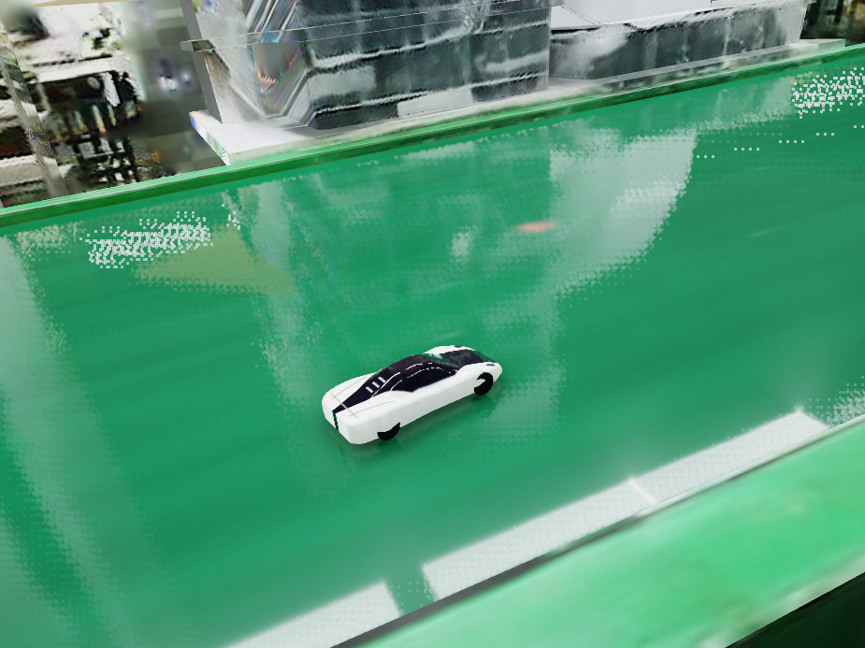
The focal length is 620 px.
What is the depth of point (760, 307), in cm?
29.3
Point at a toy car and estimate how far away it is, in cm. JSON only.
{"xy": [414, 375], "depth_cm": 24.0}
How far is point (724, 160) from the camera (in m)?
0.521
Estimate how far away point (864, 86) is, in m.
0.730
